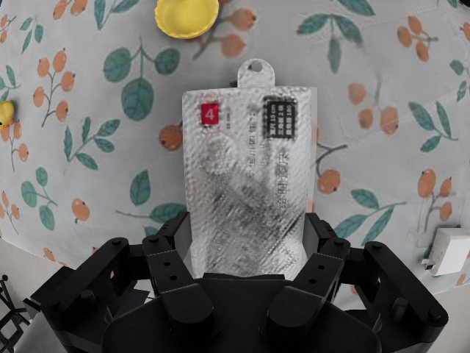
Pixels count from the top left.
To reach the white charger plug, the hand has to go right.
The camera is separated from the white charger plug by 16 centimetres.
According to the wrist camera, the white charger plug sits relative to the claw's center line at 4 centimetres down.
